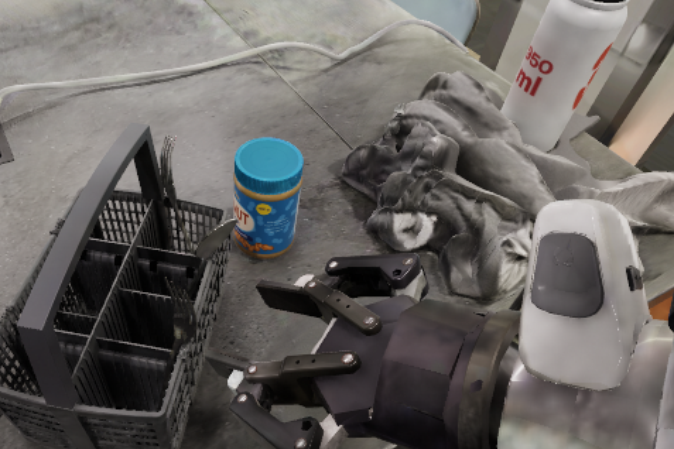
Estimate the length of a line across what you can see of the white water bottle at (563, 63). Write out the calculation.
True span ≈ 9.2 cm
Endpoints: (528, 46), (593, 79)
Span in pixels = √((593 − 528)² + (79 − 46)²) = 73 px
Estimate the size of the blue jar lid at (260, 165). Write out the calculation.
True span ≈ 7.0 cm
Endpoints: (234, 165), (302, 165)
Span in pixels = 302 − 234 = 68 px
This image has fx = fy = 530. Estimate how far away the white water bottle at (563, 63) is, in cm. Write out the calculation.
Distance = focal length × true span ÷ span in pixels = 530 × 9.2 ÷ 73 = 66.8 cm
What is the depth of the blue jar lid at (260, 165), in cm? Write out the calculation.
Distance = focal length × true span ÷ span in pixels = 530 × 7.0 ÷ 68 = 54.6 cm
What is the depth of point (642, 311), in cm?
20.8
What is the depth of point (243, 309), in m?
0.584
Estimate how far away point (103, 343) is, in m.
0.429
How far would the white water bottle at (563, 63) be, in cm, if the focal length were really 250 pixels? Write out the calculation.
Distance = focal length × true span ÷ span in pixels = 250 × 9.2 ÷ 73 = 31.5 cm
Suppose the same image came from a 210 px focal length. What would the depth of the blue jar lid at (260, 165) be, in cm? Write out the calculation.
Distance = focal length × true span ÷ span in pixels = 210 × 7.0 ÷ 68 = 21.6 cm
